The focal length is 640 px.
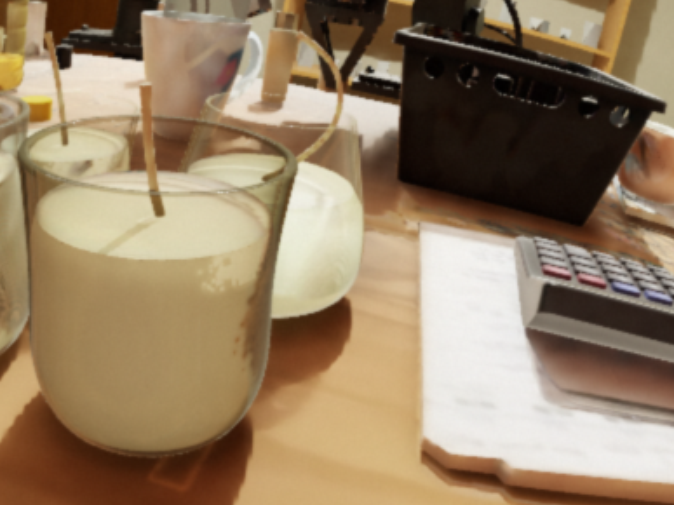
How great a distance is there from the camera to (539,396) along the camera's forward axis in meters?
0.216

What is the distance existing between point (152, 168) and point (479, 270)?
7.81 inches

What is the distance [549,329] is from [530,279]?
0.085 feet

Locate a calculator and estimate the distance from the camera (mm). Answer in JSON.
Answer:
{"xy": [660, 326], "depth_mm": 222}

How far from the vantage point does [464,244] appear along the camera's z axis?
34.5cm

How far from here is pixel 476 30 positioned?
2.527 ft

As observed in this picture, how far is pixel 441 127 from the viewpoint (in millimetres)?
424

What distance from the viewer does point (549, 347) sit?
25.1 centimetres

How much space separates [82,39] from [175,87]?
21.37 inches

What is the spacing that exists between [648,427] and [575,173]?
25.1 cm

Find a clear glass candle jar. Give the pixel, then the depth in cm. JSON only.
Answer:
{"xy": [145, 281], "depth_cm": 13.9}

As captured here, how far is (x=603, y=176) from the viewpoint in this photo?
0.415 m

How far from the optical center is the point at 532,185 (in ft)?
1.414

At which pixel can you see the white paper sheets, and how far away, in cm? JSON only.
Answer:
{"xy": [516, 385], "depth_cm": 22.1}

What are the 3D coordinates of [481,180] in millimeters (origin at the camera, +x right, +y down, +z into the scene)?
(99, -51, 437)

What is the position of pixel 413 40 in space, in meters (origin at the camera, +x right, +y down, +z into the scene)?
(0.046, -0.134, 0.390)

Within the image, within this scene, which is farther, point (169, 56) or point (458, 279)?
point (169, 56)

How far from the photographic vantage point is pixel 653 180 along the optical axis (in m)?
0.500

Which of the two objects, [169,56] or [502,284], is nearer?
[502,284]
